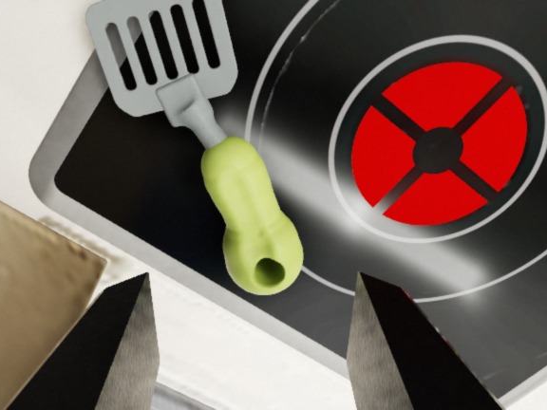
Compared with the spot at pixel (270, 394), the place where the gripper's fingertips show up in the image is higher.
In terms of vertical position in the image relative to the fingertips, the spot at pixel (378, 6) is further up.
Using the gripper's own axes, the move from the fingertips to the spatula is 0.6 cm to the left, 2.0 cm up and 3.1 cm forward.
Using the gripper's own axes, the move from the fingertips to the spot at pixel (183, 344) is 2.5 cm to the left, 5.6 cm down and 4.9 cm forward.
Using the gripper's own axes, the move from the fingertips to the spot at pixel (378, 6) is 3.1 cm to the right, 5.8 cm up and 4.8 cm forward.
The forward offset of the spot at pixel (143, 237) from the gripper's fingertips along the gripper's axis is 4.8 cm.
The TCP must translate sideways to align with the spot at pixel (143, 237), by 3.5 cm to the left.
